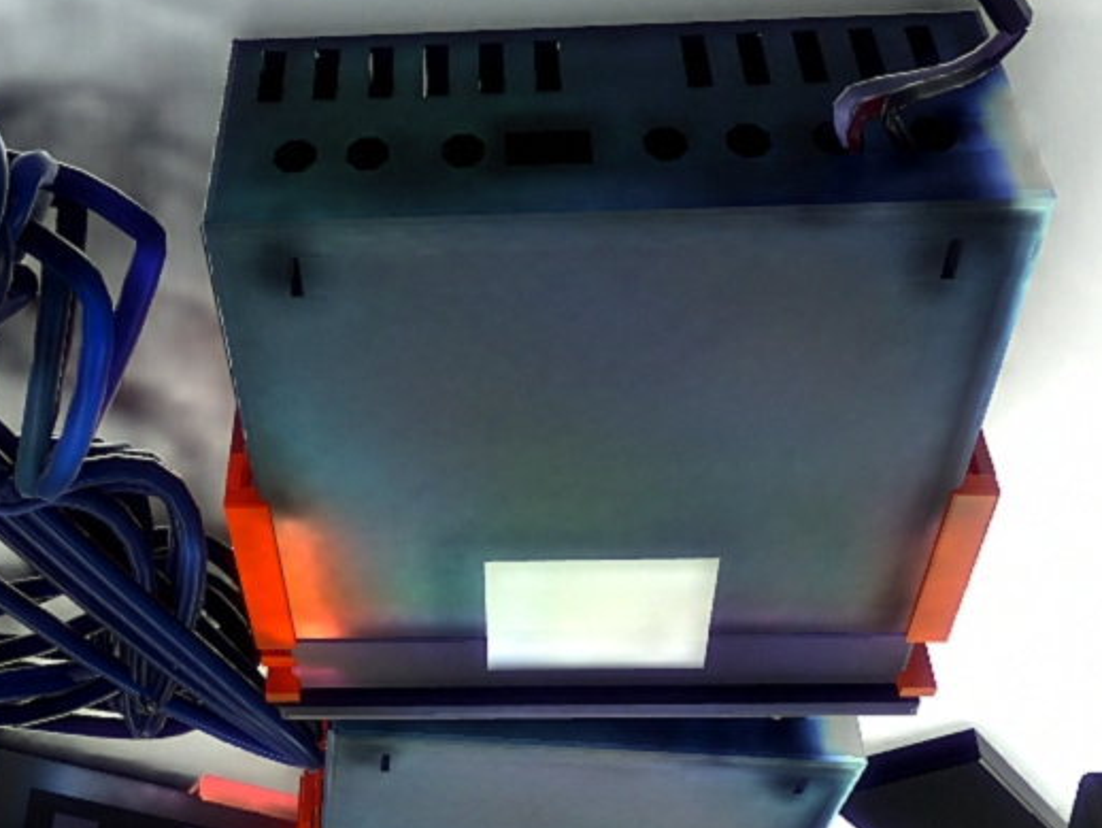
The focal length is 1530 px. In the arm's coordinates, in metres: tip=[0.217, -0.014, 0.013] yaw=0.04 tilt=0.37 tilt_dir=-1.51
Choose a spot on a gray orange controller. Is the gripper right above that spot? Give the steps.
Gray orange controller: pixel (745, 443)
Where the gripper would land: (457, 312)
Offset right in the picture ≈ 0.028 m
Offset up in the picture ≈ -0.018 m
Picture right, in the arm's axes = (cos(yaw), sin(yaw)) = (cos(0.04), sin(0.04)) = (0.999, 0.040)
Picture up, in the arm's axes = (-sin(yaw), cos(yaw)) = (-0.040, 0.999)
Move = offset right * picture right + offset up * picture up = 0.028 * (0.999, 0.040) + (-0.018) * (-0.040, 0.999) = (0.029, -0.017) m
New position = tip + move = (0.217, -0.014) + (0.029, -0.017) = (0.246, -0.031) m
Distance to move = sqrt(0.029^2 + (-0.017)^2) = 0.034 m
Lined up (within 0.02 m)? 0.034 >= 0.02, so no
